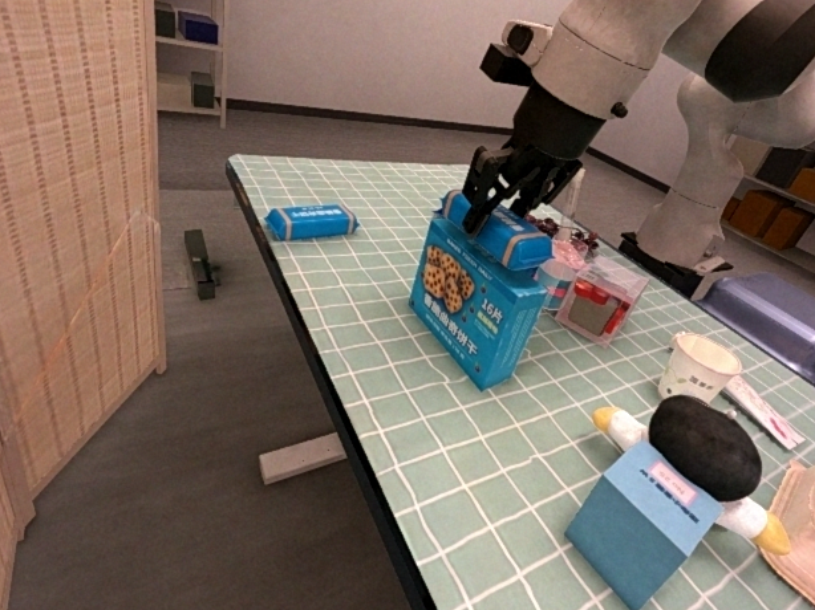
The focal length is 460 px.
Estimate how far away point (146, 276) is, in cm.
116.2
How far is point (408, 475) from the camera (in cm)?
41.0
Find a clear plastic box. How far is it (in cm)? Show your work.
Location: (593, 297)
Edges: (571, 282), (629, 315)
Apparent span = sqrt((629 - 571)^2 + (315 - 282)^2) = 67 px
Physical span ≈ 9.1 cm
Depth = focal length * physical span / apparent span = 460 * 9.1 / 67 = 62.5 cm
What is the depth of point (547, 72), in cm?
38.0
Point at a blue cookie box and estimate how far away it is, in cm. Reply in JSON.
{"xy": [482, 308], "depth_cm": 50.8}
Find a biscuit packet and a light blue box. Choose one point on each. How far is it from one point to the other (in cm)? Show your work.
Biscuit packet: pixel (518, 249), depth ≈ 45.1 cm
Light blue box: pixel (619, 527), depth ≈ 35.4 cm
Gap in the image plane ≈ 22.0 cm
Depth gap = 45.1 - 35.4 = 9.7 cm
Total distance = sqrt(gap in the image plane^2 + depth gap^2) = sqrt(22.0^2 + 9.7^2) = 24.0 cm
